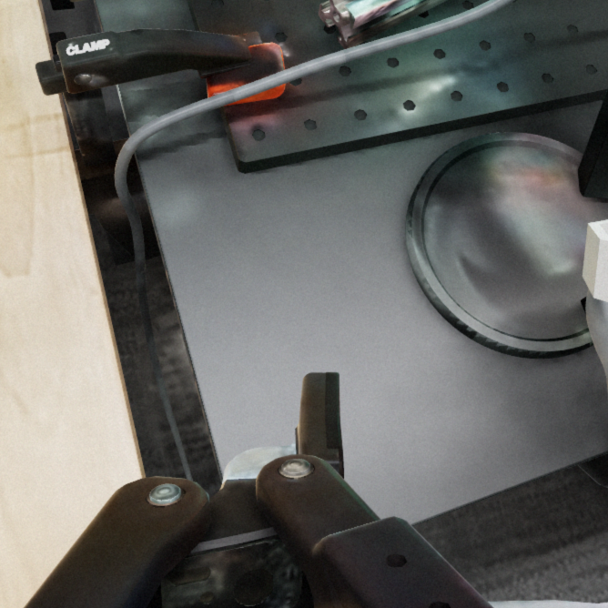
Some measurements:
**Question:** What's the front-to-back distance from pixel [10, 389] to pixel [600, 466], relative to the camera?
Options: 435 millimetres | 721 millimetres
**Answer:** 721 millimetres

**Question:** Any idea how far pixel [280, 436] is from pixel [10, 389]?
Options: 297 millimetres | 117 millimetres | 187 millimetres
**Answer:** 117 millimetres

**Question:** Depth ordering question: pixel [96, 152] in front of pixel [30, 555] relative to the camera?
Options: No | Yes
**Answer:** No

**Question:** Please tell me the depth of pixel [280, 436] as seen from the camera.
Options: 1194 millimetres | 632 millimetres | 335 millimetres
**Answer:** 335 millimetres

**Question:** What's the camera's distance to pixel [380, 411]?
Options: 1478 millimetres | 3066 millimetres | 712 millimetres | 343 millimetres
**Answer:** 343 millimetres

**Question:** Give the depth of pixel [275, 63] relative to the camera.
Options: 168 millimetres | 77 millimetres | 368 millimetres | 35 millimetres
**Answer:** 368 millimetres

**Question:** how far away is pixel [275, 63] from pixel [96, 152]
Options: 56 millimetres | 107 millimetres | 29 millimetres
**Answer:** 107 millimetres

